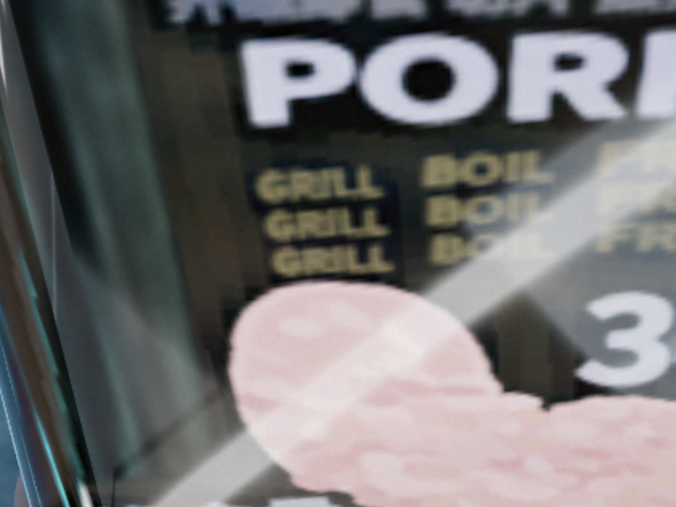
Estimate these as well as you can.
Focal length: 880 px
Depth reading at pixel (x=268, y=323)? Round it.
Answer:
~3 inches.
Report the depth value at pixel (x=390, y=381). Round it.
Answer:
~3 inches.
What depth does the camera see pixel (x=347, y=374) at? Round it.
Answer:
~3 inches.
